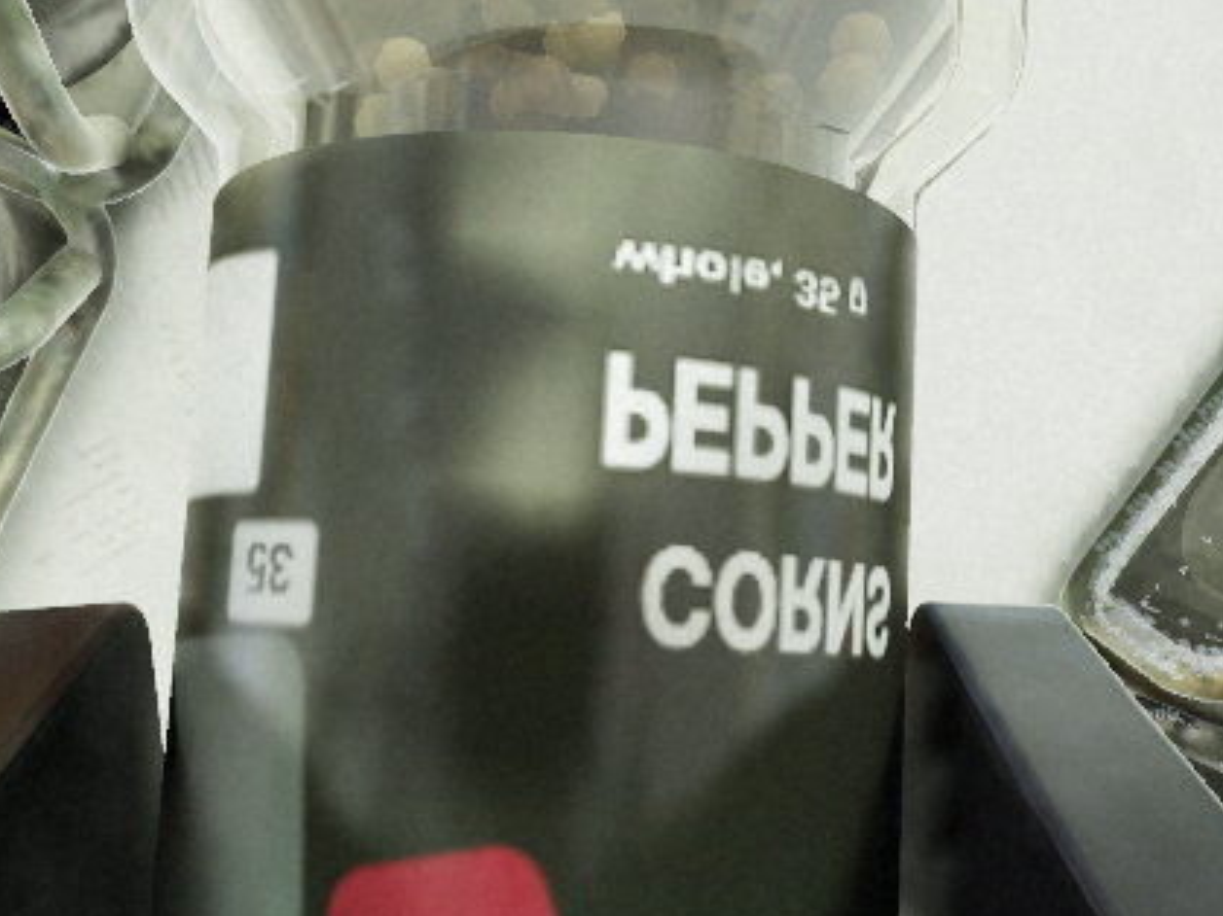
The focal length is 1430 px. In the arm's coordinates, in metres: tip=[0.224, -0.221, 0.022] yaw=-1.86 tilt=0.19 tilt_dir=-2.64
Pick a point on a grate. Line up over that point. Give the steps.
Grate: at (1125, 649)
Where the gripper would land: (511, 687)
Offset right in the image: about 0.115 m
Offset up in the image: about -0.086 m (measured parallel to the ground, though from here the point appears above the landing spot)
Image right, in the arm's axes = (cos(yaw), sin(yaw)) = (cos(-1.86), sin(-1.86)) = (-0.285, -0.958)
Image up, in the arm's axes = (-sin(yaw), cos(yaw)) = (0.958, -0.285)
Move = offset right * image right + offset up * image up = 0.115 * (-0.285, -0.958) + (-0.086) * (0.958, -0.285) = (-0.115, -0.086) m
Goal = tip + move = (0.224, -0.221) + (-0.115, -0.086) = (0.109, -0.307) m
Distance to move = sqrt((-0.115)^2 + (-0.086)^2) = 0.144 m
Lined up to begin with (within 0.02 m)? 0.144 >= 0.02, so no
